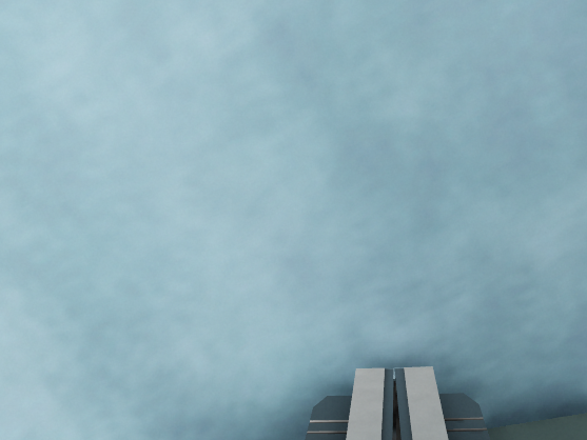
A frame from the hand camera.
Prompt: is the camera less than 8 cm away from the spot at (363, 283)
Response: No

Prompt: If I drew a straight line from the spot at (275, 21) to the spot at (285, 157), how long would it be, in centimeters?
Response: 2 cm or so.

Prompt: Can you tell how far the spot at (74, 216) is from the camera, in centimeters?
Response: The camera is 14 cm from the spot at (74, 216).

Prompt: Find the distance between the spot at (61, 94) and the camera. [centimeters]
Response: Looks like 13 cm.

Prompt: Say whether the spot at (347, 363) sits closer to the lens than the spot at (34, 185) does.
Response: No

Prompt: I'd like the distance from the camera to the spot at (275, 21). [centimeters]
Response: 13 cm, roughly.

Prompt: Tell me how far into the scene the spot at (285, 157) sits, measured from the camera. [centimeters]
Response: I'd say 14 cm.

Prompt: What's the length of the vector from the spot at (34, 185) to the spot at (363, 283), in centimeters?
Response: Close to 6 cm.

